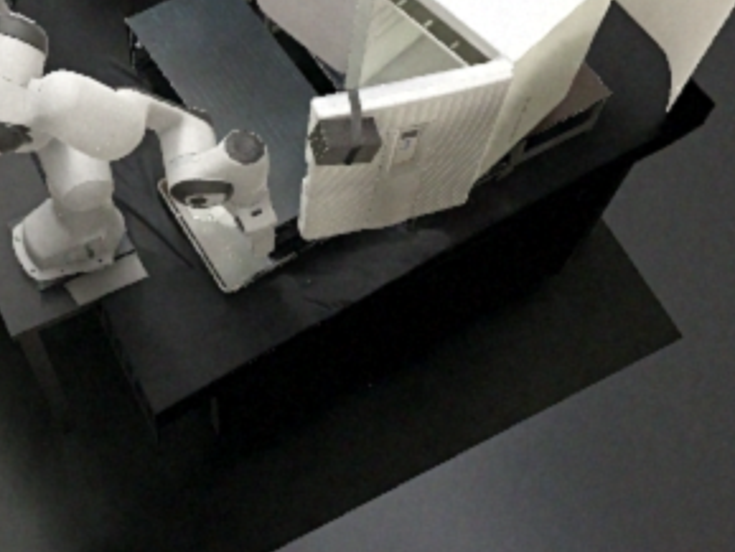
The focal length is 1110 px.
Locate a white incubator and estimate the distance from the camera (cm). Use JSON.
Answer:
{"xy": [464, 3], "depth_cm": 187.3}

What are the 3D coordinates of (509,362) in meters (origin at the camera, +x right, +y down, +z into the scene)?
(0.395, 0.240, 3.087)

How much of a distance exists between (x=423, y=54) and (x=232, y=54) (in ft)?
1.337

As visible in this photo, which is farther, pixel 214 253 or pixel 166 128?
pixel 214 253

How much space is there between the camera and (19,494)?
110.06 inches

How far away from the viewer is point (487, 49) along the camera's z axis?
73.19 inches

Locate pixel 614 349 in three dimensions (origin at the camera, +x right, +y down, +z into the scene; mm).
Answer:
(696, 208, 3138)

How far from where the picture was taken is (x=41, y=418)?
2.882 m

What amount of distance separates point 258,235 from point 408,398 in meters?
1.096

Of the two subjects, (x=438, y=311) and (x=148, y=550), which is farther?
(x=438, y=311)

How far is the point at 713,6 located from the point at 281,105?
0.964 m

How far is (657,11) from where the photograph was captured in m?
2.625

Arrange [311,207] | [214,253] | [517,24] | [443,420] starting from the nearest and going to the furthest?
[517,24], [311,207], [214,253], [443,420]

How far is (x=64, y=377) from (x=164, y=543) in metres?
0.513

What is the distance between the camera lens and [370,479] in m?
2.907

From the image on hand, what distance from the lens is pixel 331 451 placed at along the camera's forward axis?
2.927 meters

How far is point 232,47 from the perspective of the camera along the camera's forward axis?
237.1 centimetres

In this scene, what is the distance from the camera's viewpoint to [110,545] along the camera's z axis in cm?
276.8
